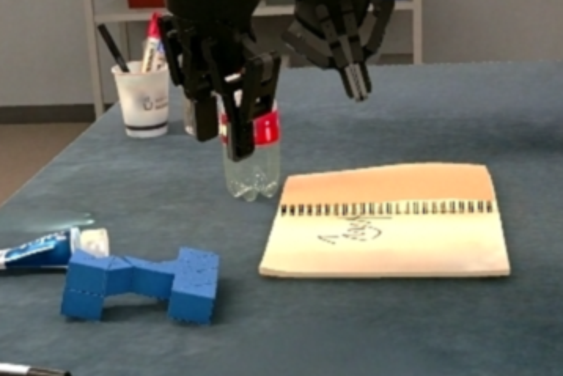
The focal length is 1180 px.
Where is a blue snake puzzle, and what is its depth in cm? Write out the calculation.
Location: (195, 282)
Edge pixels: (66, 281), (216, 286)
Span in the image = sqrt((216 - 66)^2 + (286 - 281)^2) = 150 px
Real span ≈ 11.9 cm
Depth = focal length * real span / span in the image = 1180 * 11.9 / 150 = 93.6 cm
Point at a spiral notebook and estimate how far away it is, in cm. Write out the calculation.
Location: (337, 221)
Edge pixels: (275, 220), (500, 220)
Span in the image = 500 - 275 = 225 px
Real span ≈ 20.5 cm
Depth = focal length * real span / span in the image = 1180 * 20.5 / 225 = 107.5 cm
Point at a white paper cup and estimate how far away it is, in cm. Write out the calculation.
Location: (139, 114)
Edge pixels: (119, 99), (167, 99)
Span in the image = 167 - 119 = 48 px
Real span ≈ 5.9 cm
Depth = focal length * real span / span in the image = 1180 * 5.9 / 48 = 145.0 cm
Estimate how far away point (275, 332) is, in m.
0.89
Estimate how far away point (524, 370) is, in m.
0.80
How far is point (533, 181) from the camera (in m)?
1.18
